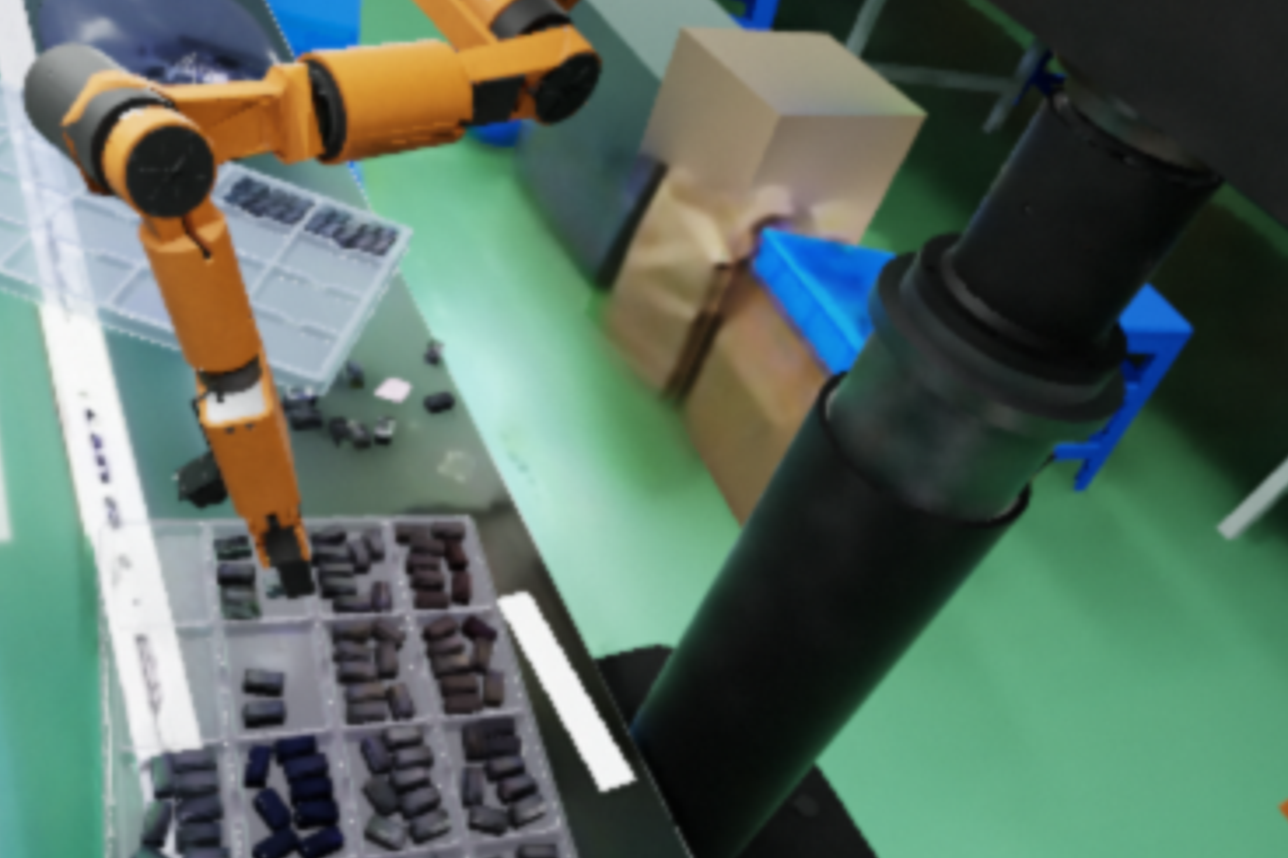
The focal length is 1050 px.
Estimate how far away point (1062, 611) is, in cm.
223.3
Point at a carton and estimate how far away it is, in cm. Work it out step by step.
Position in the image: (719, 190)
Opposite edges: (644, 388), (821, 35)
Span in the image = sqrt((821 - 644)**2 + (388 - 35)**2) = 395 px
True span ~ 79.3 cm
Depth = focal length * true span / span in the image = 1050 * 79.3 / 395 = 210.8 cm
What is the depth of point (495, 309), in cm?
237.3
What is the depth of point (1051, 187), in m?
0.544
